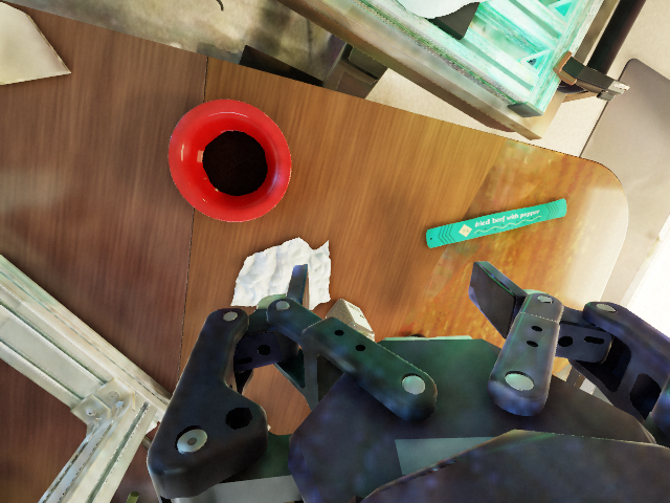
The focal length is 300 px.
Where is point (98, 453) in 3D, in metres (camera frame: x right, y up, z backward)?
(-0.269, -0.229, -0.345)

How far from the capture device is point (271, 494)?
0.221 feet

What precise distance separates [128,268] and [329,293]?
29.7 centimetres

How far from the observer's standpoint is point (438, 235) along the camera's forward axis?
496 millimetres

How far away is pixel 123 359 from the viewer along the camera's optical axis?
0.452m

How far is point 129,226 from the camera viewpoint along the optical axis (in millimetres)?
419

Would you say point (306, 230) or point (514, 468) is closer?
point (514, 468)

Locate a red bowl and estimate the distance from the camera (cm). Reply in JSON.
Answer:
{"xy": [204, 149], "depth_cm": 40.1}

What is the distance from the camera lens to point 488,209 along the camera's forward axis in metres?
0.510

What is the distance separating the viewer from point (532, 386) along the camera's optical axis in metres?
0.071

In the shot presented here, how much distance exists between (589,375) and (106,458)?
467 millimetres

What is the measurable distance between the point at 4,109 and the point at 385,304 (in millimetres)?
571

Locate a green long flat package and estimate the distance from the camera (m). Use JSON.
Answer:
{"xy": [432, 237], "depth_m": 0.496}

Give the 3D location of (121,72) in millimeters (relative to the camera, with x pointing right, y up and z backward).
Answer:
(-263, 220, -374)

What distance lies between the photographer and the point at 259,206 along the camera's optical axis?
0.398m

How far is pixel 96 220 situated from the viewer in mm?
410

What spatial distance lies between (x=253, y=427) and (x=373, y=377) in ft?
0.097

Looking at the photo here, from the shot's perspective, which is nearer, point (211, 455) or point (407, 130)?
point (211, 455)

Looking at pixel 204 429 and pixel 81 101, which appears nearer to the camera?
pixel 204 429
